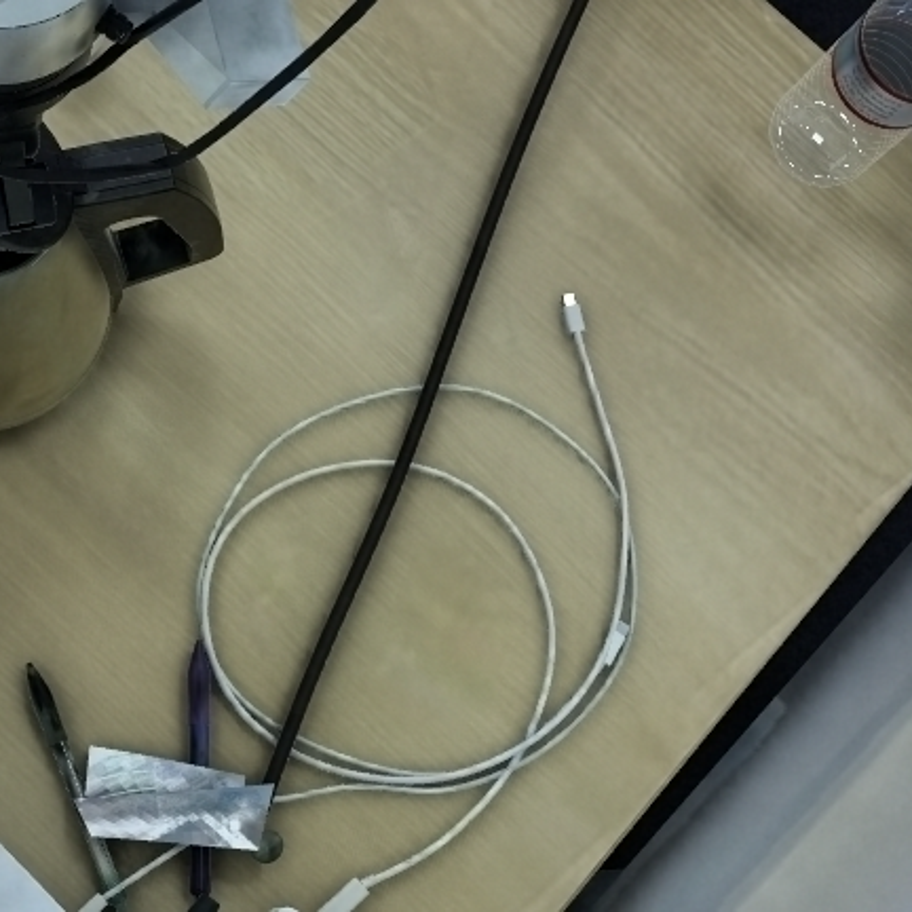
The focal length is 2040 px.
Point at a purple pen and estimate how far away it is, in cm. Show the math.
Position in the image: (197, 752)
Endpoints: (199, 640), (199, 766)
Apparent size = 766 - 640 = 126 px
Real size ≈ 6.6 cm
Distance = focal length × real size / apparent size = 2040 × 6.6 / 126 = 106.9 cm
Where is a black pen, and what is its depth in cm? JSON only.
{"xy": [43, 706], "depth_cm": 104.8}
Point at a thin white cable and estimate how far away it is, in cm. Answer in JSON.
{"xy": [623, 636], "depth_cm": 109.8}
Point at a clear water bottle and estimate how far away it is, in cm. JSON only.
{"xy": [847, 93], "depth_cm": 108.0}
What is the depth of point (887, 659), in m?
1.082
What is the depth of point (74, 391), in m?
1.099
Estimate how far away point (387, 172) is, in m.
1.150
